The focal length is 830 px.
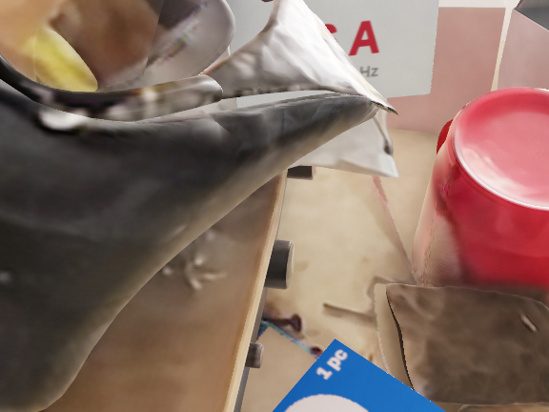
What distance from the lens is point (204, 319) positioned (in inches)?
9.09

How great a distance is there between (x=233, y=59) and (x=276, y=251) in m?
0.212

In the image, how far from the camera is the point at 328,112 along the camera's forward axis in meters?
0.132

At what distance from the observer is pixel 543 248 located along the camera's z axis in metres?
0.327

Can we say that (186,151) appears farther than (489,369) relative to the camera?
No

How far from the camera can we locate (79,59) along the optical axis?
0.171m

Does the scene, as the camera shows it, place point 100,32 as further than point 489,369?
No

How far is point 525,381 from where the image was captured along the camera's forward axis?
0.315 meters

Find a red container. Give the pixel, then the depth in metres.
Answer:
(518,207), 0.315 metres

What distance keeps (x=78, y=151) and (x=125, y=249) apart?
2.4cm

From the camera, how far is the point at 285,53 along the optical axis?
13.5cm

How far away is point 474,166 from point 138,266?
9.04 inches

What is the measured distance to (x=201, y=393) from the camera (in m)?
0.218

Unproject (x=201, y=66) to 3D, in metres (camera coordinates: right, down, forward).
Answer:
(-0.018, -0.035, 0.205)

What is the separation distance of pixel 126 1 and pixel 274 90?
0.087 m

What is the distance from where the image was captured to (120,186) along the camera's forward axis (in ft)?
0.351

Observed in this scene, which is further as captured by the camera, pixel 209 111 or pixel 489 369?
pixel 489 369

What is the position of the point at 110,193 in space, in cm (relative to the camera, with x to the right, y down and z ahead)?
(-2.1, -0.2, 10.8)
